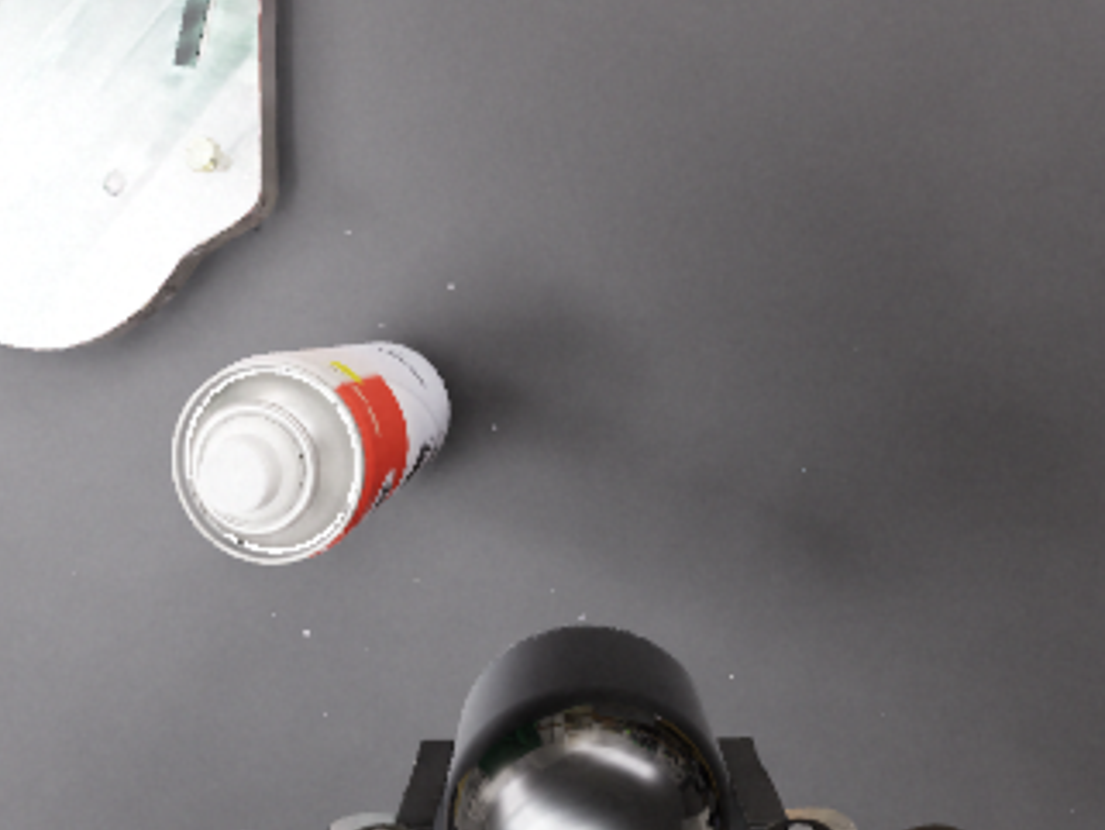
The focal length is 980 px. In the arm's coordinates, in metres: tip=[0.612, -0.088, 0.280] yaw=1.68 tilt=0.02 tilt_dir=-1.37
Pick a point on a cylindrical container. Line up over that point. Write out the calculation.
Cylindrical container: pixel (325, 442)
Where the gripper would land: (587, 555)
Offset right in the image ≈ -0.062 m
Offset up in the image ≈ 0.062 m
Image right, in the arm's axes = (cos(yaw), sin(yaw)) = (cos(1.68), sin(1.68)) = (-0.109, 0.994)
Image up, in the arm's axes = (-sin(yaw), cos(yaw)) = (-0.994, -0.109)
Move = offset right × image right + offset up × image up = -0.062 × (-0.109, 0.994) + 0.062 × (-0.994, -0.109) = (-0.055, -0.068) m
New position = tip + move = (0.612, -0.088) + (-0.055, -0.068) = (0.557, -0.156) m
Length of the move = √((-0.055)² + (-0.068)²) = 0.087 m
Lined up already (within 0.02 m)? 0.087 ≥ 0.02, so no
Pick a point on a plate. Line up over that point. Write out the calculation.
Plate: pixel (43, 36)
Where the gripper would land: (587, 555)
Offset right in the image ≈ -0.218 m
Offset up in the image ≈ 0.213 m
Image right, in the arm's axes = (cos(yaw), sin(yaw)) = (cos(1.68), sin(1.68)) = (-0.109, 0.994)
Image up, in the arm's axes = (-sin(yaw), cos(yaw)) = (-0.994, -0.109)
Move = offset right × image right + offset up × image up = -0.218 × (-0.109, 0.994) + 0.213 × (-0.994, -0.109) = (-0.188, -0.240) m
New position = tip + move = (0.612, -0.088) + (-0.188, -0.240) = (0.424, -0.328) m
Length of the move = √((-0.188)² + (-0.240)²) = 0.305 m
Lined up already (within 0.02 m)? 0.305 ≥ 0.02, so no
